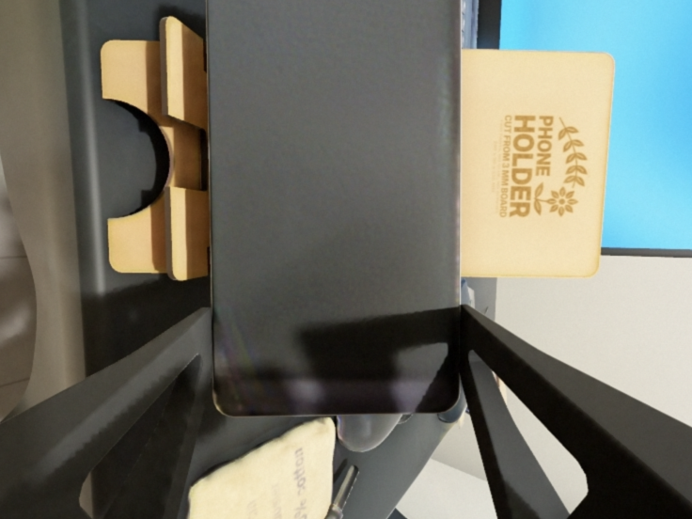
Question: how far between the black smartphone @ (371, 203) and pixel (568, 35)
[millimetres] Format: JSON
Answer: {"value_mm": 399}

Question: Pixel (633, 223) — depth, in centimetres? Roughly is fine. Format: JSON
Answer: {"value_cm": 36}

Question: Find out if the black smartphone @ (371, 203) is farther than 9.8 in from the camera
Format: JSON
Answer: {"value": false}

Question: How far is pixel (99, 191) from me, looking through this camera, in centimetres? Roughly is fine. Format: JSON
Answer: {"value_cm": 14}

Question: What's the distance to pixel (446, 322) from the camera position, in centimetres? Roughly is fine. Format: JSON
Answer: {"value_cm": 11}

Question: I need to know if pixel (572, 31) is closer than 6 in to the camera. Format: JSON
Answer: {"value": false}

